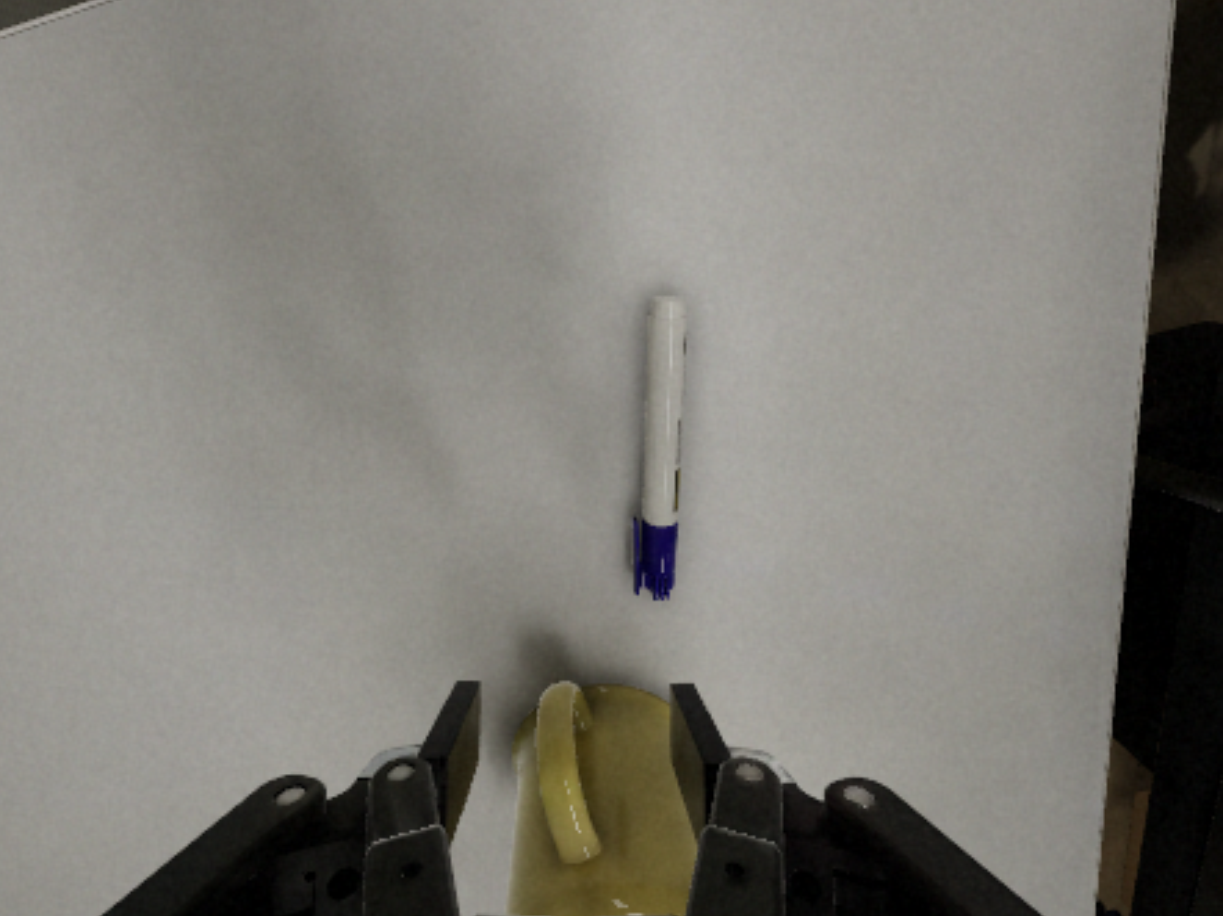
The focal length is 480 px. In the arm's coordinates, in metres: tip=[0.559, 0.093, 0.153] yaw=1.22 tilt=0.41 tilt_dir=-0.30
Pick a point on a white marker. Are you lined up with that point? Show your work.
White marker: pixel (668, 424)
Where the gripper would land: (573, 543)
Error right in the picture ~ 0.036 m
Error up in the picture ~ 0.064 m
Picture right, in the arm's axes = (cos(yaw), sin(yaw)) = (cos(1.22), sin(1.22)) = (0.344, 0.939)
Picture up, in the arm's axes = (-sin(yaw), cos(yaw)) = (-0.939, 0.344)
Move = error right * picture right + error up * picture up = 0.036 * (0.344, 0.939) + 0.064 * (-0.939, 0.344) = (-0.048, 0.056) m
Goal = tip + move = (0.559, 0.093) + (-0.048, 0.056) = (0.511, 0.149) m
Distance to move = sqrt((-0.048)**2 + 0.056**2) = 0.074 m
Lined up (within 0.02 m)? 0.074 >= 0.02, so no
